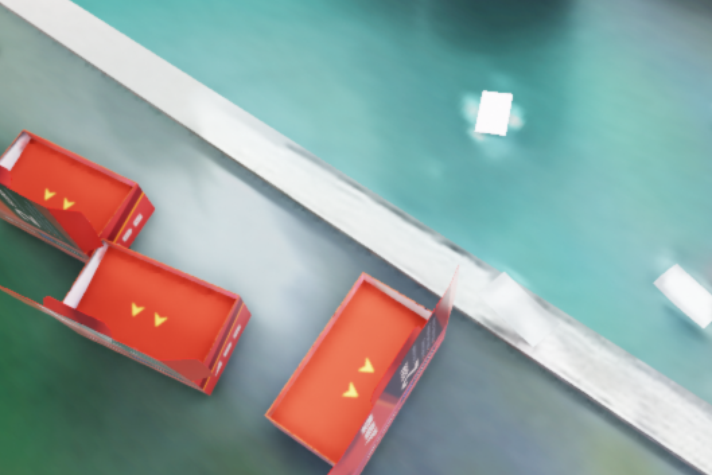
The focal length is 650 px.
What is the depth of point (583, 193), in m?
0.596
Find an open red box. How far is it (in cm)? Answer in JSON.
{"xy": [376, 333], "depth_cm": 53.8}
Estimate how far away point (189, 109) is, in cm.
68.2
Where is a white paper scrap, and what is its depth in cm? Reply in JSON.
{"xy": [517, 307], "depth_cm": 55.9}
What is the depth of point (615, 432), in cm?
52.0
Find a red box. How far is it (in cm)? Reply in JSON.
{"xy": [116, 280], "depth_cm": 58.3}
